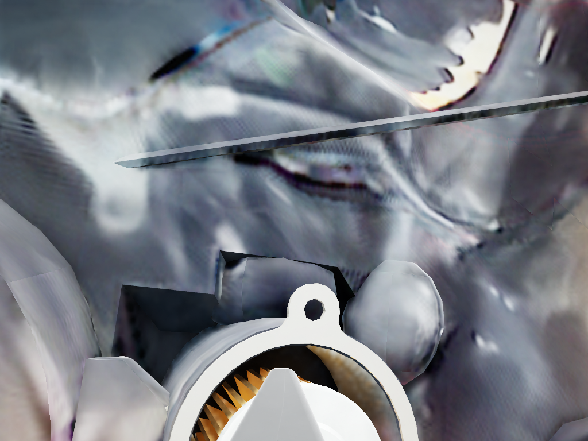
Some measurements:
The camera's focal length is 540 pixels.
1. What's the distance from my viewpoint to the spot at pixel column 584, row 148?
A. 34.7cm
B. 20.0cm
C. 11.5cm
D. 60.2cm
B. 20.0cm
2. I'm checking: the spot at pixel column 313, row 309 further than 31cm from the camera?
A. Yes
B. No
B. No
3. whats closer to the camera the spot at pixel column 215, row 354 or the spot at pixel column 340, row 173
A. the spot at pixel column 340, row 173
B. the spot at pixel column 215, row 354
B. the spot at pixel column 215, row 354
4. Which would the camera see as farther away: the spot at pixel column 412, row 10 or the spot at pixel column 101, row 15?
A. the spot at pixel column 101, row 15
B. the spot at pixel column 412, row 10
B. the spot at pixel column 412, row 10
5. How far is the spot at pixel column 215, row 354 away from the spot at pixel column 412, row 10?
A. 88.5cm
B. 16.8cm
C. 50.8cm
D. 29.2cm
B. 16.8cm
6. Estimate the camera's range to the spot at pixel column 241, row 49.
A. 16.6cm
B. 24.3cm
A. 16.6cm
